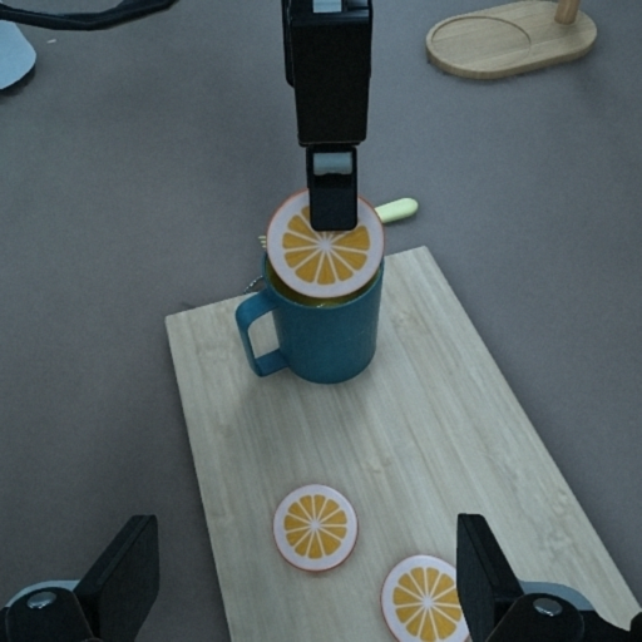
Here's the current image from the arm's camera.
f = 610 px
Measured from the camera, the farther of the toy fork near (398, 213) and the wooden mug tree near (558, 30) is the wooden mug tree.
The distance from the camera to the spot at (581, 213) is 0.584 m.
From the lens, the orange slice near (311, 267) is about 0.294 m away.
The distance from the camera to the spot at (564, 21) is 0.762 m.
